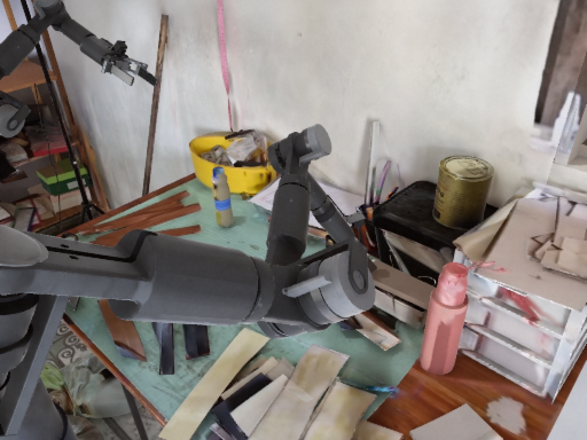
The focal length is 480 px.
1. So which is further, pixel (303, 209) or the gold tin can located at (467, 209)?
Probably the gold tin can located at (467, 209).
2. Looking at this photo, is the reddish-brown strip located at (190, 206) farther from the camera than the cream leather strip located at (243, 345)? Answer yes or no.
yes
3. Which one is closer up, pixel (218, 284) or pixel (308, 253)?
pixel (218, 284)
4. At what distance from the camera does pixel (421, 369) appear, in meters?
About 0.947 m.
